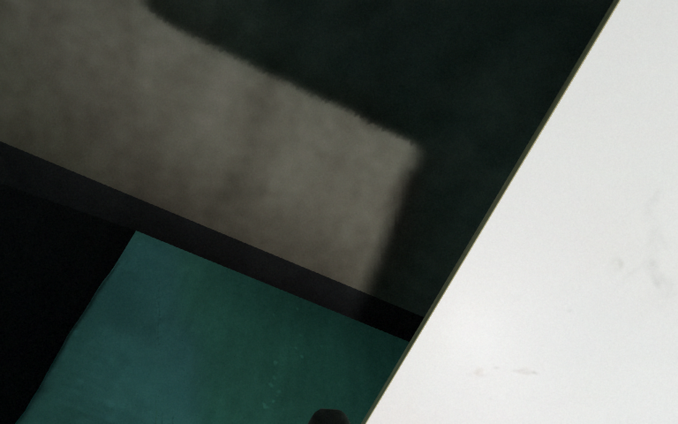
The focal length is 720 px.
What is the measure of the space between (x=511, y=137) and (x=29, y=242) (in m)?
0.774

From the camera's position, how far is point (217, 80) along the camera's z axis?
1.035 m

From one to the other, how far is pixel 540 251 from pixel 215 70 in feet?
2.489

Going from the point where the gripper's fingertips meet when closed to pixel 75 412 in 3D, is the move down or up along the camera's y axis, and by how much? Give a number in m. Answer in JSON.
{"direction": "down", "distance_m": 0.186}

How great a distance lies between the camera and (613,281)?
1.199 feet

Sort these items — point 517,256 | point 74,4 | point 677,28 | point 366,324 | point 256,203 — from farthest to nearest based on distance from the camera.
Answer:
point 366,324 → point 256,203 → point 74,4 → point 517,256 → point 677,28

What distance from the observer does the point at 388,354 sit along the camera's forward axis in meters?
1.158

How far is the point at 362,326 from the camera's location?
1.194 meters

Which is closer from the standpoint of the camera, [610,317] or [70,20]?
[610,317]

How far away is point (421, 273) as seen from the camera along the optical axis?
1.162 metres

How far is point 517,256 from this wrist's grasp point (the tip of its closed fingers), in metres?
0.262

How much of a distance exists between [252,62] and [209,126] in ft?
0.387

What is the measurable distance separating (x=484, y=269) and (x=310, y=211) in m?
0.765

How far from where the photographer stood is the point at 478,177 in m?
1.090

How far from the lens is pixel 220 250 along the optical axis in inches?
45.29

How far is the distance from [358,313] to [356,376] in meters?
0.146

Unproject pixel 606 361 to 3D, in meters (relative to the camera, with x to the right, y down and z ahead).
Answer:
(0.144, 0.081, 0.386)

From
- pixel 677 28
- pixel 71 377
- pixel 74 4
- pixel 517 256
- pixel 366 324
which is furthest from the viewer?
pixel 366 324

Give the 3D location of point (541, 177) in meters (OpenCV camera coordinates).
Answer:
(0.097, -0.017, 0.343)

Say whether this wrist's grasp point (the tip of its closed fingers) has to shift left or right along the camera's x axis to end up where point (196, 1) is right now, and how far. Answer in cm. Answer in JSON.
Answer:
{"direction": "left", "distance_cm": 19.5}

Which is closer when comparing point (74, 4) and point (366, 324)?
point (74, 4)

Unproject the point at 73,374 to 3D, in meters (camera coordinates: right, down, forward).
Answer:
(-0.310, 0.190, 0.838)

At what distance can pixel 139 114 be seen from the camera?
3.472 ft

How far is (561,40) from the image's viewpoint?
1003 mm

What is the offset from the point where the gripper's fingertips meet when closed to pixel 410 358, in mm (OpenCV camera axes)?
(41, 42, 272)

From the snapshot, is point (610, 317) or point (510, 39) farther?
point (510, 39)

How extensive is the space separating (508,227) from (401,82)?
70.5 cm
